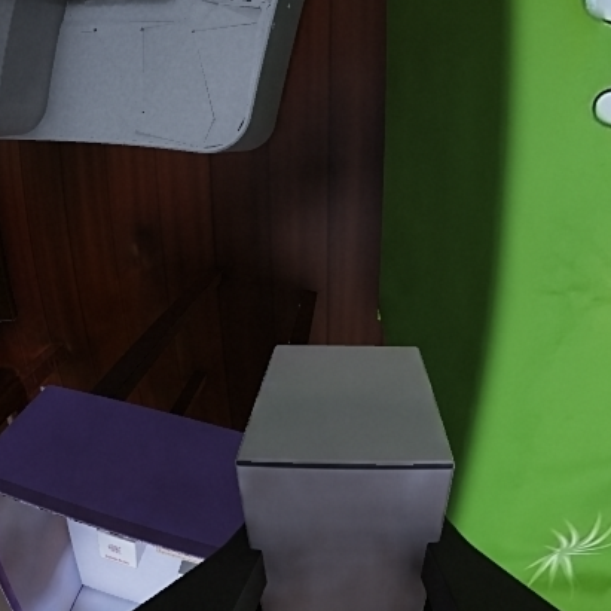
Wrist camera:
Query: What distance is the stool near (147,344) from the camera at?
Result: 20.0 in
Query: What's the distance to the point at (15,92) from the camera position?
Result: 16.7 in
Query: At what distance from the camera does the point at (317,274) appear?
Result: 31.6 in
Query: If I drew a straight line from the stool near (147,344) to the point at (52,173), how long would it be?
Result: 19.8 in
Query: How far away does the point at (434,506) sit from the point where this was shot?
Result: 2.5 in
